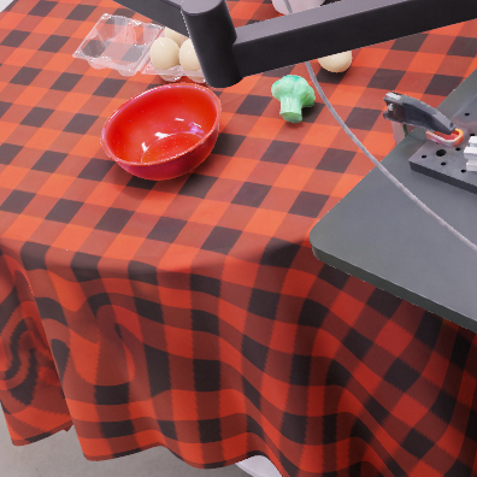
Along the camera's viewing axis, the red bowl at (180, 127) is 1.9 m out.
The z-distance from the camera to the clear plastic egg carton at (111, 47) is 2.0 m.
